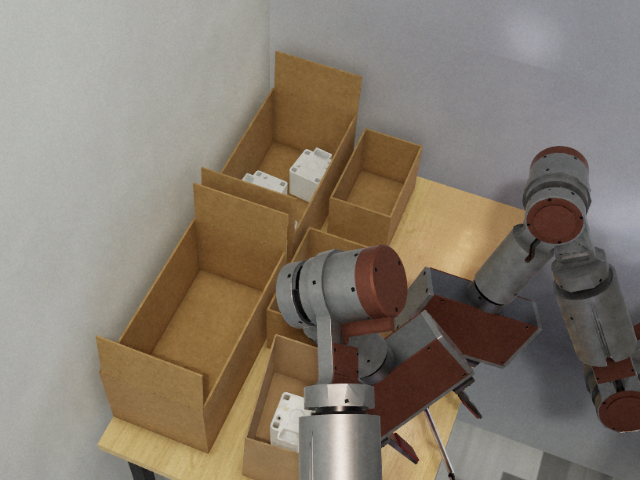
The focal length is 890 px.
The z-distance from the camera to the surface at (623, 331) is 103 centimetres.
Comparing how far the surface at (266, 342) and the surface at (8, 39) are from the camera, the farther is the surface at (266, 342).
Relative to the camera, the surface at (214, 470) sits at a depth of 119 centimetres.
